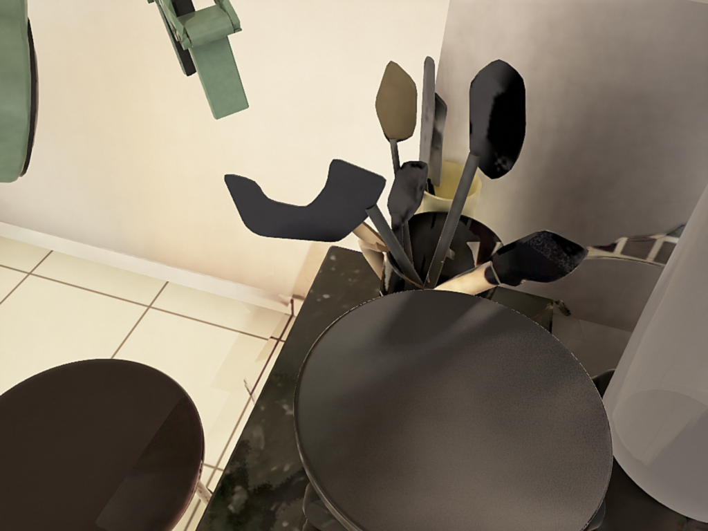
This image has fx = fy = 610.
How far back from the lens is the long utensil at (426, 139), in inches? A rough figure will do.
about 22 in

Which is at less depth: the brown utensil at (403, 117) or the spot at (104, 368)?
the brown utensil at (403, 117)

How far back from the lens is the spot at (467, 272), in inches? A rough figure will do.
about 19 in

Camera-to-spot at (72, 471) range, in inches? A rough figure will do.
about 36 in

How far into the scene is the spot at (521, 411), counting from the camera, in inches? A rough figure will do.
about 13 in

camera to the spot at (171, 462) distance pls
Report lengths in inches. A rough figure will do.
about 37 in

